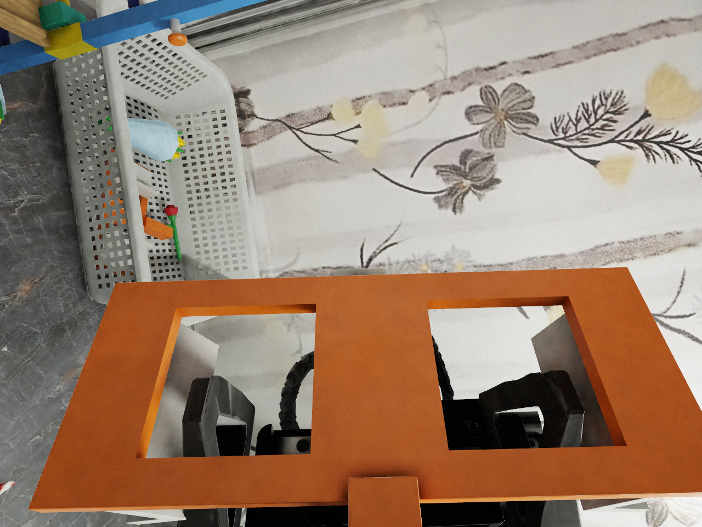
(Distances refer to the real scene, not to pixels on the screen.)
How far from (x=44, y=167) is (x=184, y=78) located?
24.1 centimetres

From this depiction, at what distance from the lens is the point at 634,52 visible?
1.926 ft

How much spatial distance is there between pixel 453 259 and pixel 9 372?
55.3cm

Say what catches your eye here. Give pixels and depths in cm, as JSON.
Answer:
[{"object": "tulips", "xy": [166, 144], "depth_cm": 56.8}, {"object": "plastic basket", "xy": [185, 101], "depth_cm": 65.0}, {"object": "orange holder", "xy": [629, 438], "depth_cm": 9.7}]

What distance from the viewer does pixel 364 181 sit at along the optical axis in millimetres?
675

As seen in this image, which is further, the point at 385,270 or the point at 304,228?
the point at 304,228

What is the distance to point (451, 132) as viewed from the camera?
642 mm

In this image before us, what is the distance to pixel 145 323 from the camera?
0.391ft

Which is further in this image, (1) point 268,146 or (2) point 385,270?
(1) point 268,146

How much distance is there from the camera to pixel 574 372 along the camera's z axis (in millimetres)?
135

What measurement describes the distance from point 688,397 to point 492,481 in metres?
0.054

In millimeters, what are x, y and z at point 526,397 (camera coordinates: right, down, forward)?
(56, 43, 135)

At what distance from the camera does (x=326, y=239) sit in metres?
0.697

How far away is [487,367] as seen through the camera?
66.5cm

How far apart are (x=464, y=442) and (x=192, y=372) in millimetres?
115

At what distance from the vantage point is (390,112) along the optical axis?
65.9 cm

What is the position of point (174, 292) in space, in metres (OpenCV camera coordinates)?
(-0.052, 0.009, 0.126)

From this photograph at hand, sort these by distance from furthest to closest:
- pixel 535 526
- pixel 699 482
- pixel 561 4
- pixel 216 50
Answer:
pixel 216 50 > pixel 561 4 > pixel 535 526 > pixel 699 482
